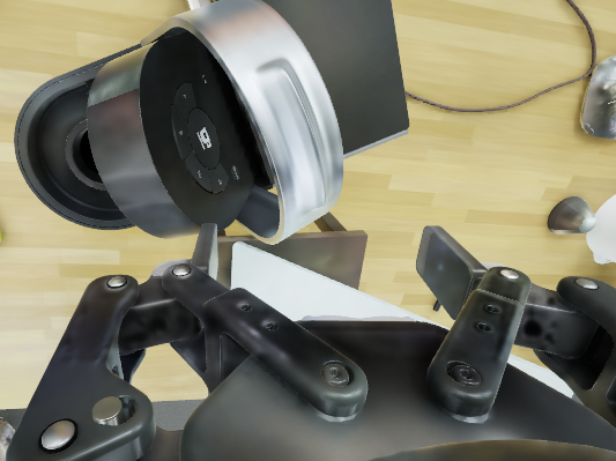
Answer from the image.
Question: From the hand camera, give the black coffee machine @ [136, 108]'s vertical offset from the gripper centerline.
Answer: up: 5.2 centimetres

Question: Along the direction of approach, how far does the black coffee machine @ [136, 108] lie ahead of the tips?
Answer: 1.9 centimetres

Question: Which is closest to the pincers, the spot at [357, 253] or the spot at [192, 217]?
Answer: the spot at [192, 217]

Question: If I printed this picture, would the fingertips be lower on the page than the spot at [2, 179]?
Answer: yes

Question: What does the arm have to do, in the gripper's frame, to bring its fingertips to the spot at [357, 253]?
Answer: right: 9.7 centimetres, down: 14.2 centimetres, forward: 23.8 centimetres

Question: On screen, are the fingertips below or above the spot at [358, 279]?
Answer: above

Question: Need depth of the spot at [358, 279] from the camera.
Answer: 46.4 centimetres

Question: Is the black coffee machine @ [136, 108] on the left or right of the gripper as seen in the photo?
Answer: left

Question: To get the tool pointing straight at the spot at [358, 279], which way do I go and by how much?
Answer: right: 10.3 centimetres, down: 17.8 centimetres

